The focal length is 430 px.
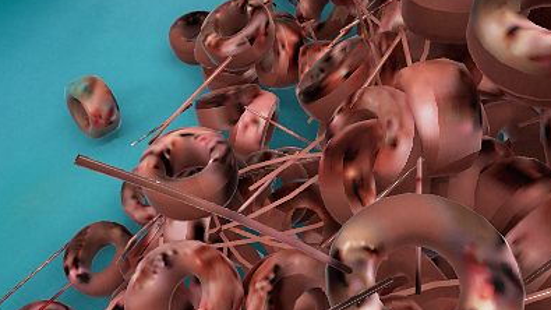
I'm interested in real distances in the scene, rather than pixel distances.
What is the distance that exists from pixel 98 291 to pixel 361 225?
4.27 inches

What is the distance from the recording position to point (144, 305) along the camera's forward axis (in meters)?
0.09

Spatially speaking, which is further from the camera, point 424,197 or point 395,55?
point 395,55

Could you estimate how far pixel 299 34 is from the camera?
15.8 cm

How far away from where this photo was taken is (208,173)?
105 mm

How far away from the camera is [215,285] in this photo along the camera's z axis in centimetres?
8.8

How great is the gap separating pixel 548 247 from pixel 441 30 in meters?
0.06

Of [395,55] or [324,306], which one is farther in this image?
[395,55]

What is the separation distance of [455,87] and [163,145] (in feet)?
0.23

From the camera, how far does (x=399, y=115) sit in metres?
0.09

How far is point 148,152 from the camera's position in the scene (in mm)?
112

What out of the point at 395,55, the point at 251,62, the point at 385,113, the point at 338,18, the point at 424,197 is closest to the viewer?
the point at 424,197

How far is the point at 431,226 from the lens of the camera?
2.51 inches

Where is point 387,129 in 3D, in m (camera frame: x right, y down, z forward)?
(0.023, -0.005, 0.094)

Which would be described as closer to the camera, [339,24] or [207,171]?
[207,171]

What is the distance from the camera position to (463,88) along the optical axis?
92 millimetres

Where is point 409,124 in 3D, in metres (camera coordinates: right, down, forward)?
(0.028, -0.006, 0.093)

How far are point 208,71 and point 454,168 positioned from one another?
0.11m

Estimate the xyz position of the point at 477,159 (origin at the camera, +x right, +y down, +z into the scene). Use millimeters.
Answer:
(46, 1, 104)

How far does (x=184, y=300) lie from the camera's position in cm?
11.8

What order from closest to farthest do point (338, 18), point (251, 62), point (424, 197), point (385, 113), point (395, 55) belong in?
point (424, 197) < point (385, 113) < point (395, 55) < point (251, 62) < point (338, 18)

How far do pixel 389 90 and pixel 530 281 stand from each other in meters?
0.05

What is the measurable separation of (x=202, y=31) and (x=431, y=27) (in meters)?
0.08
